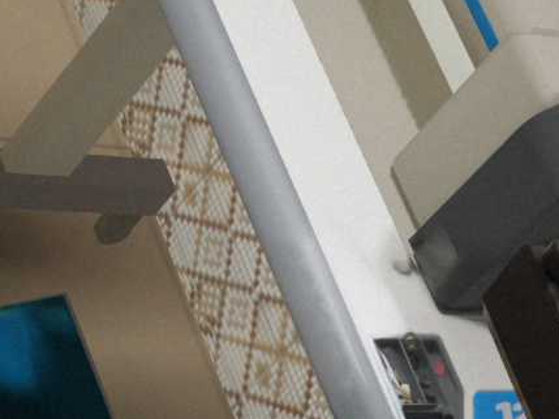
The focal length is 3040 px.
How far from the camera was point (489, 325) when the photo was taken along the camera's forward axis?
2644 mm

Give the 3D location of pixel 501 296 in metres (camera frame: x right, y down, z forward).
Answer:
(0.191, 0.075, 2.620)

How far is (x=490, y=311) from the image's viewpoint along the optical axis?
262.3 cm

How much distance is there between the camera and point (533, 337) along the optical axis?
254.7cm

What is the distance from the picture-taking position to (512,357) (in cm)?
256.1

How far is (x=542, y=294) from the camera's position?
256.4 centimetres

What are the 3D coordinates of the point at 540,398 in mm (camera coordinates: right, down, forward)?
(214, 156, 2498)

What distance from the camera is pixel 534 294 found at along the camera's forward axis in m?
2.575

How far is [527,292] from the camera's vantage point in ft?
8.487

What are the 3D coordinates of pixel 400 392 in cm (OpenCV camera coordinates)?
(11.9, 17.9, 297.2)

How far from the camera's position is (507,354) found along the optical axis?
257.0cm

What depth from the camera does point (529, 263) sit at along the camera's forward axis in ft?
8.542
